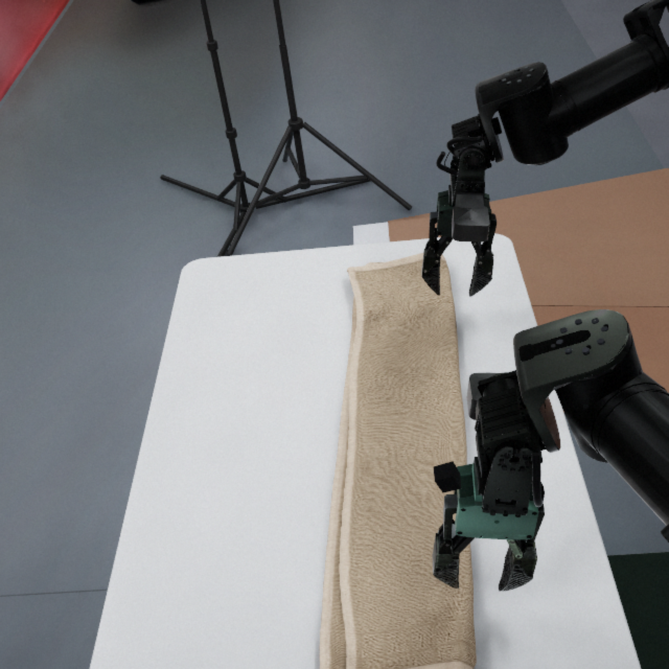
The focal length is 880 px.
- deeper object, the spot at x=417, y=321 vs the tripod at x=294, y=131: The tripod at x=294, y=131
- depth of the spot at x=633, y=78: 1.2 metres
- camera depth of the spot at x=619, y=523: 2.0 metres
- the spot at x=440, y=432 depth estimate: 1.2 metres
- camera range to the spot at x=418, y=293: 1.4 metres
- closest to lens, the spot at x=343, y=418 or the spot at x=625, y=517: The spot at x=343, y=418
